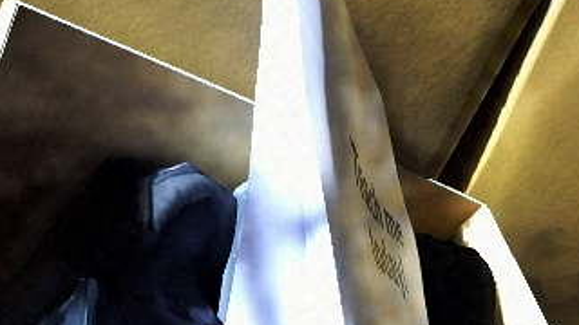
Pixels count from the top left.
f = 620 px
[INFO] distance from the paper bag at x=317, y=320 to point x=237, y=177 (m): 0.255
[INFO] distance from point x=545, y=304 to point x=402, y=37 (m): 0.347
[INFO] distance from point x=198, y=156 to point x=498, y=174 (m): 0.273
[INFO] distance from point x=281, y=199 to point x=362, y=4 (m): 0.259
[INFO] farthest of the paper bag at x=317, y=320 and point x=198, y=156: point x=198, y=156
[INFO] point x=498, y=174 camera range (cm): 54.6
